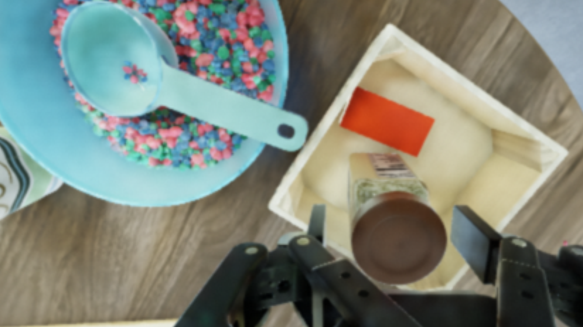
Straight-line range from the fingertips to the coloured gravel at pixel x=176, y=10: 17.4 cm.
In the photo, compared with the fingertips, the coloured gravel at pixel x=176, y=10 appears higher.
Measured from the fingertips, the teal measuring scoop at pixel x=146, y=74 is 17.4 cm away.
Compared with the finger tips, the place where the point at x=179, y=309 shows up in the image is lower.
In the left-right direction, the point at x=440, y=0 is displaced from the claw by 4.9 cm to the right.
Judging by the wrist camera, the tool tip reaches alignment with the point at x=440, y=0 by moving up.
